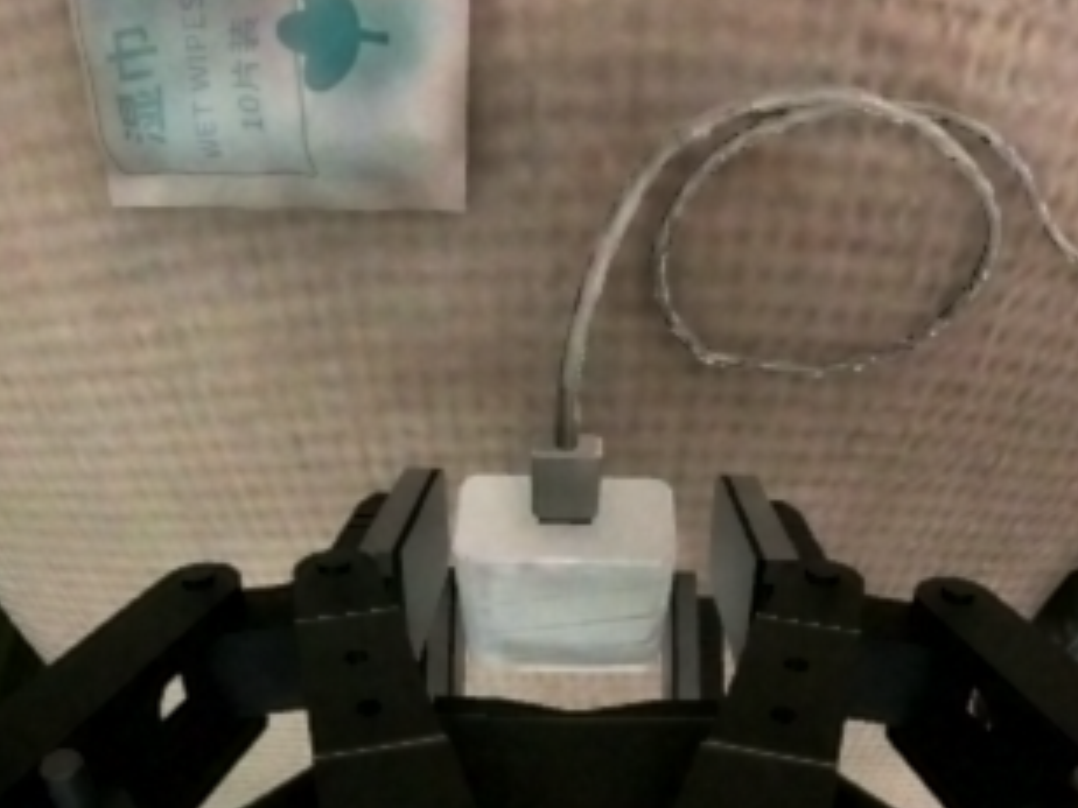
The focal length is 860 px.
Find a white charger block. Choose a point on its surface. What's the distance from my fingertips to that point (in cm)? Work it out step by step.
Where the fingertips would meet: pixel (579, 527), depth ≈ 15.4 cm
White charger block: pixel (509, 585), depth ≈ 19.6 cm
Forward = object depth - fingertip depth = 19.6 - 15.4 = 4.2 cm
Right of the fingertips ≈ -1.9 cm
Down from the fingertips ≈ 1.8 cm
Distance = √(forward² + right² + down²) = √(4.2² + (-1.9)² + 1.8²) = 4.9 cm
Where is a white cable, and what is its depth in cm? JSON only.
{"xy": [607, 243], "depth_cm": 15.1}
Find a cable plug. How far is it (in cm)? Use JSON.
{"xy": [558, 491], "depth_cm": 18.9}
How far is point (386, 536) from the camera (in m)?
0.122
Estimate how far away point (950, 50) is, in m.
0.183
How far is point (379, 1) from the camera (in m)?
0.156
